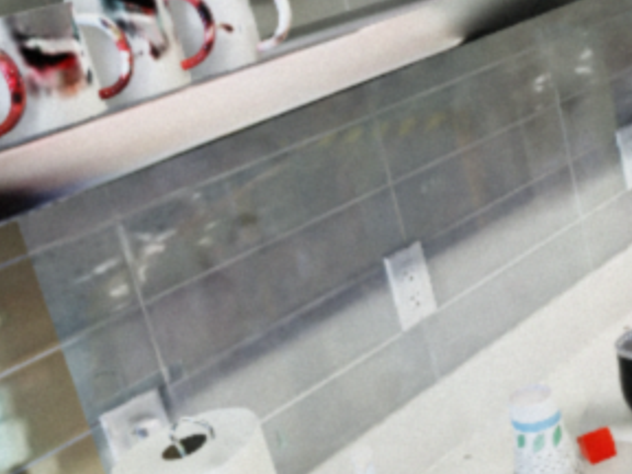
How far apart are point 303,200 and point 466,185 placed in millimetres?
310

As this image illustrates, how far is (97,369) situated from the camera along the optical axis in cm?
109.7

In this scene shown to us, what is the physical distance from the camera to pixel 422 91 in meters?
1.368

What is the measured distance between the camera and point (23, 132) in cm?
74.1

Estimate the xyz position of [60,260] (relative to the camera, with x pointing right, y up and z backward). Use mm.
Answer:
(-273, -22, -1060)

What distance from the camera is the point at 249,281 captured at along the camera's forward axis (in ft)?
3.968

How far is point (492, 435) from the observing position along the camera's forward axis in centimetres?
144.7

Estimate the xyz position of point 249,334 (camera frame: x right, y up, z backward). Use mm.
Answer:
(-81, -120, -1215)

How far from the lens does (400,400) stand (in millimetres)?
1382

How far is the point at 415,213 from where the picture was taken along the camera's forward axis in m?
1.377

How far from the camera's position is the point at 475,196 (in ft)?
4.761

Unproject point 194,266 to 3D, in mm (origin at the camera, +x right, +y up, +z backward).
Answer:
(-143, -33, -1160)

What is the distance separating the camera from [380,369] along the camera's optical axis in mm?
1355
